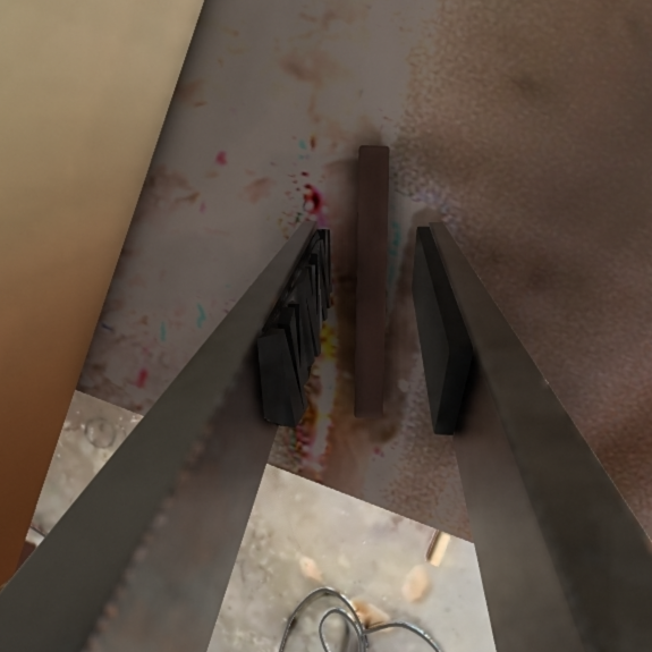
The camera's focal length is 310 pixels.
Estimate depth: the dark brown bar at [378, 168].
8.6cm
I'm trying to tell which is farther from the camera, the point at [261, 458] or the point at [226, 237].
the point at [226, 237]
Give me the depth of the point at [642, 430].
9.4cm
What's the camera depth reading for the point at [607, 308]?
8.9cm
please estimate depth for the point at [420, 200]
9.4cm
